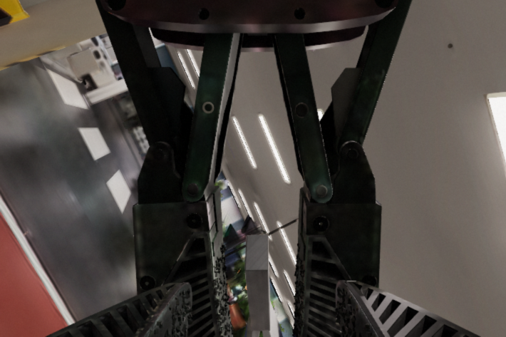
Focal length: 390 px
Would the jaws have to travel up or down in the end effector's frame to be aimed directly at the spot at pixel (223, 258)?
down
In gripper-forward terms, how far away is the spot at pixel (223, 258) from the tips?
4.6 cm
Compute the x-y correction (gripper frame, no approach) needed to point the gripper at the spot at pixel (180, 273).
left by 2.8 cm; down by 1.6 cm
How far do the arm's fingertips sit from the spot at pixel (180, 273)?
4.5 cm
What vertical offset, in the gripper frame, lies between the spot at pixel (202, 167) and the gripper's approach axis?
up by 2.1 cm
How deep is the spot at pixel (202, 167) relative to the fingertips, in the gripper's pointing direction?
3.3 cm
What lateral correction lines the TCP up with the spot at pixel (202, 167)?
left by 1.9 cm
